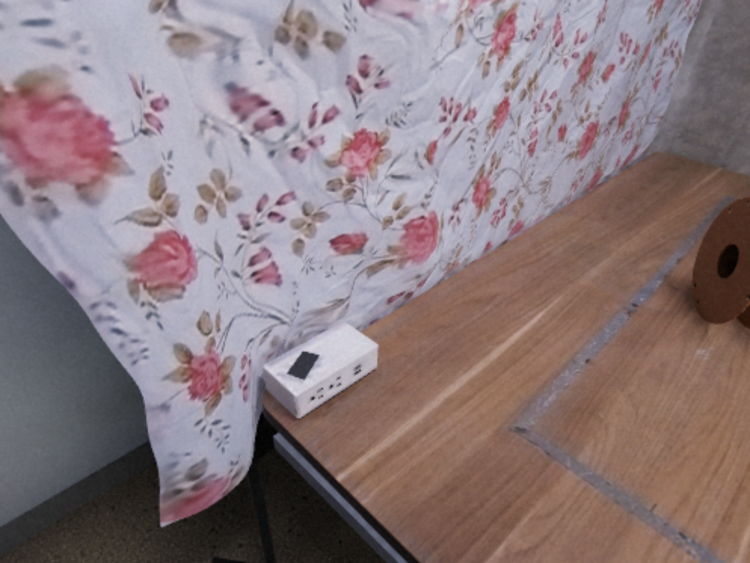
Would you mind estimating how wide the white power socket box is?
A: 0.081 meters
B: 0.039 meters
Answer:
A: 0.081 meters
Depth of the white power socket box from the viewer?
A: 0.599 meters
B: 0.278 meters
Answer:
A: 0.599 meters
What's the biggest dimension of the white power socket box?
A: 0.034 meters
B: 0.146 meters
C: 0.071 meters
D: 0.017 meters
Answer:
B: 0.146 meters
